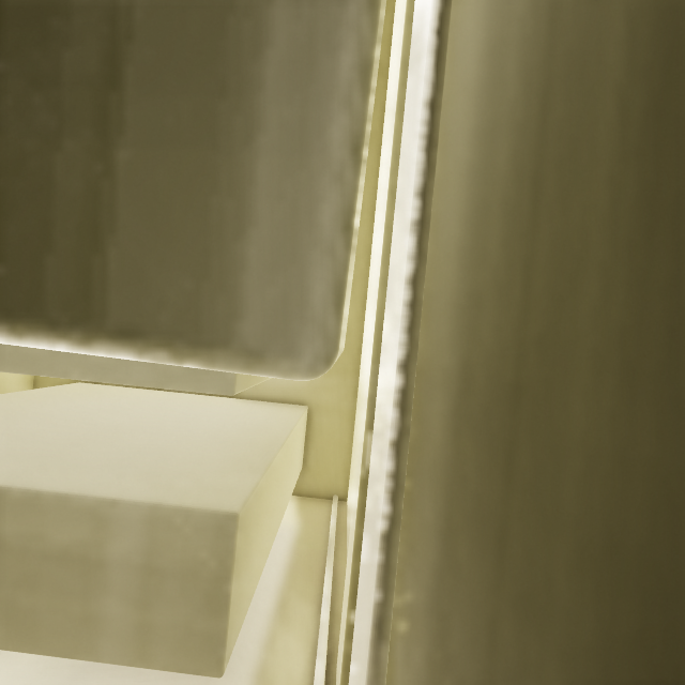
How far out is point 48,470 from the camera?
0.379ft

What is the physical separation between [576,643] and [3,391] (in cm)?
40.7

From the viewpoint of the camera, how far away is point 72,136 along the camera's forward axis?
40 mm

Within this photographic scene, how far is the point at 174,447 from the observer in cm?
14.8

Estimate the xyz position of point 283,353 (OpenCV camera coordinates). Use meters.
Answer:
(-0.009, 0.002, 0.040)

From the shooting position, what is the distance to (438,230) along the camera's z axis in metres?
0.091

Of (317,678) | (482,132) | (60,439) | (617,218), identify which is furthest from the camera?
(60,439)

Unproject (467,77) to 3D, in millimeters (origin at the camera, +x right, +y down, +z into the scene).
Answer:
(35, -75, 77)

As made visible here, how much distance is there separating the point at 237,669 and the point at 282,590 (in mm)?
43

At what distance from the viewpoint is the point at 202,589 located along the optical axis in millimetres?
100

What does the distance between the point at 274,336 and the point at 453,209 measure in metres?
0.068

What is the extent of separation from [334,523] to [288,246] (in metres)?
0.250

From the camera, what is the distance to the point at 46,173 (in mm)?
40

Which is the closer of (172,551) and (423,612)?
(423,612)

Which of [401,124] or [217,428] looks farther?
[217,428]

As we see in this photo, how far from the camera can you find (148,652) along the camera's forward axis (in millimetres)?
101

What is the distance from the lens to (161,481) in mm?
116

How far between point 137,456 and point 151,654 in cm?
7.5

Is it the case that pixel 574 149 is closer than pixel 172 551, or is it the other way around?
pixel 574 149

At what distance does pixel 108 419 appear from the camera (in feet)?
0.596

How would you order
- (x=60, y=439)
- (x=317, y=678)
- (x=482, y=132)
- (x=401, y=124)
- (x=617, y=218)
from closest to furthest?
(x=617, y=218) → (x=482, y=132) → (x=401, y=124) → (x=317, y=678) → (x=60, y=439)

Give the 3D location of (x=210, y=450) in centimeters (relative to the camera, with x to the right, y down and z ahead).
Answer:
(-7.3, 5.9, 15.0)

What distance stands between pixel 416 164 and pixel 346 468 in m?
0.284
